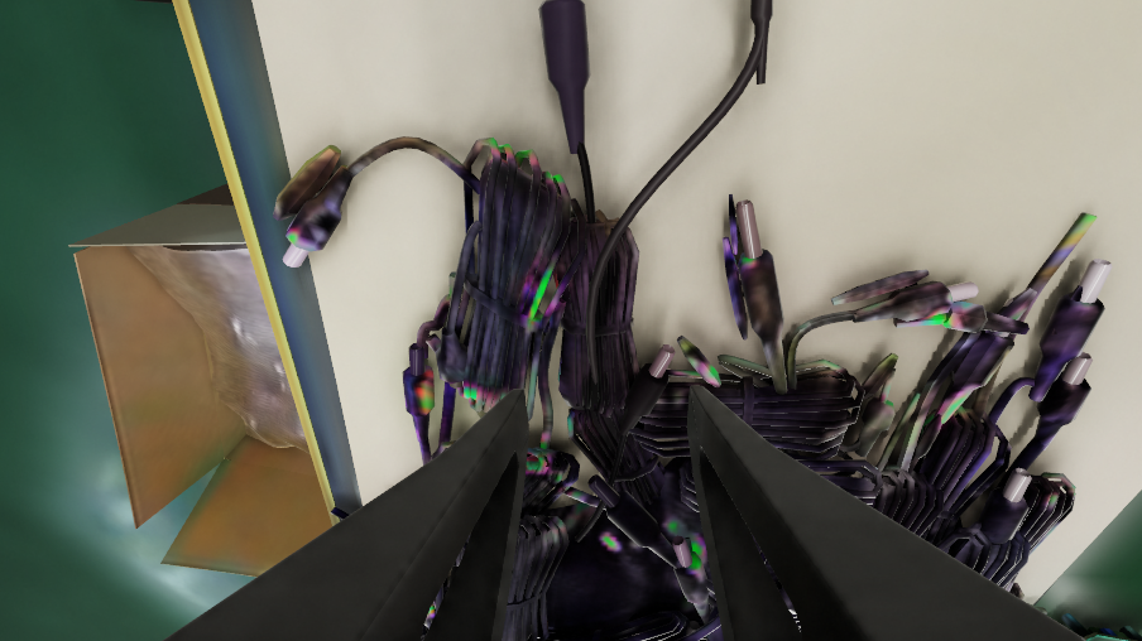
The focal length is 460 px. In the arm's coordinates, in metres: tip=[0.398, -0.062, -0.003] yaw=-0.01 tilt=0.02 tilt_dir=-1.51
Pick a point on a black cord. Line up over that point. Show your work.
Black cord: pixel (589, 376)
Going straight down, the gripper lands at: (605, 319)
Gap right in the image ≈ -0.006 m
Gap up in the image ≈ -0.022 m
Image right, in the arm's axes = (cos(yaw), sin(yaw)) = (cos(-0.01), sin(-0.01)) = (1.000, -0.010)
Image up, in the arm's axes = (-sin(yaw), cos(yaw)) = (0.010, 1.000)
Move = gap right × image right + gap up × image up = -0.006 × (1.000, -0.010) + (-0.022) × (0.010, 1.000) = (-0.006, -0.022) m
New position = tip + move = (0.398, -0.062) + (-0.006, -0.022) = (0.392, -0.084) m
Distance to move = √((-0.006)² + (-0.022)²) = 0.023 m
Lined up before moving (within 0.02 m)? 0.023 ≥ 0.02, so no
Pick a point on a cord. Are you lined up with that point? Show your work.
Cord: pixel (772, 415)
Going straight down, the gripper lands at: (605, 319)
Gap right in the image ≈ 0.060 m
Gap up in the image ≈ -0.043 m
Image right, in the arm's axes = (cos(yaw), sin(yaw)) = (cos(-0.01), sin(-0.01)) = (1.000, -0.010)
Image up, in the arm's axes = (-sin(yaw), cos(yaw)) = (0.010, 1.000)
Move = gap right × image right + gap up × image up = 0.060 × (1.000, -0.010) + (-0.043) × (0.010, 1.000) = (0.060, -0.044) m
New position = tip + move = (0.398, -0.062) + (0.060, -0.044) = (0.458, -0.106) m
Distance to move = √(0.060² + (-0.044)²) = 0.074 m
Lined up (within 0.02 m)? 0.074 ≥ 0.02, so no
